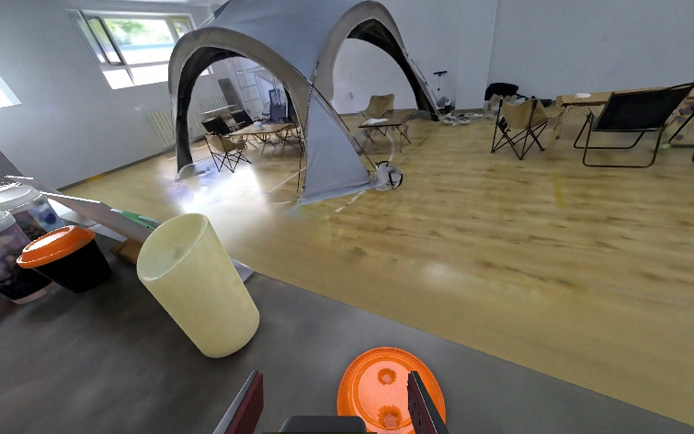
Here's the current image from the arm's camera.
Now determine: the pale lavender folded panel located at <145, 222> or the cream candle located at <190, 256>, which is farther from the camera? pale lavender folded panel
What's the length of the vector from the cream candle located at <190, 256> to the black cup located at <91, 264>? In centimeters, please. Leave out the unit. 34.6
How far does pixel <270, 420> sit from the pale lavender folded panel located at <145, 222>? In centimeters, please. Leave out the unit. 24.2
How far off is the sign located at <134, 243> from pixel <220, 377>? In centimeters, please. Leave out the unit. 38.0
